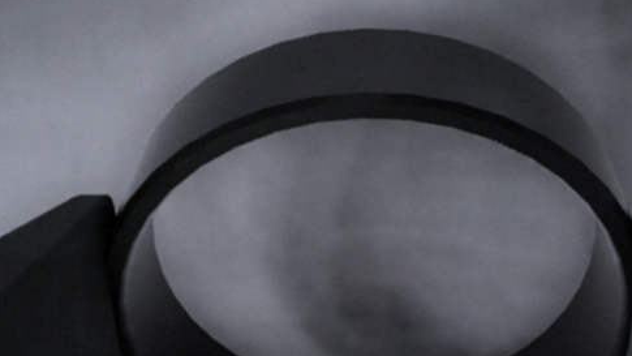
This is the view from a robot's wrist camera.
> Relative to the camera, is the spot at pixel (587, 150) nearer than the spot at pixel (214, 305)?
yes
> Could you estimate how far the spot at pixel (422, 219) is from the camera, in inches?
4.6
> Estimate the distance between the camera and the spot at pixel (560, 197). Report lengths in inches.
4.5
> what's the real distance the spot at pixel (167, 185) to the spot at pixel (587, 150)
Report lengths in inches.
1.2
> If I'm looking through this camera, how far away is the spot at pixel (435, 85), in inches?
3.6
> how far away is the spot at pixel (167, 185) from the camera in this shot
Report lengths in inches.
3.7
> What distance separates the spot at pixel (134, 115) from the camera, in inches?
4.6
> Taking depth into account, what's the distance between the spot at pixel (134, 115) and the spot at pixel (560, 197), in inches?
1.5
